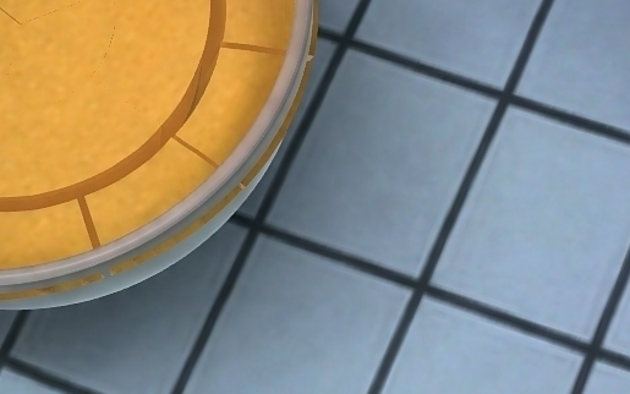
Say the depth of the spot at (202, 36). Measure in cm. Answer: Close to 37.0 cm.
Work out how far the spot at (40, 92) is from the camera's viewpoint. Measure in cm. Answer: Its depth is about 37.3 cm.
Give me the depth of the spot at (255, 20). Measure in cm. Answer: It's 37.4 cm away.
Guess how far the spot at (170, 171) is from the lens. Measure in cm. Answer: About 36.1 cm from the camera.
I want to know how far the spot at (246, 152) is from the camera. Measure in cm. Answer: Roughly 35.4 cm.
The spot at (113, 12) and the spot at (255, 20): distance, in cm? Answer: That's roughly 2.8 cm.
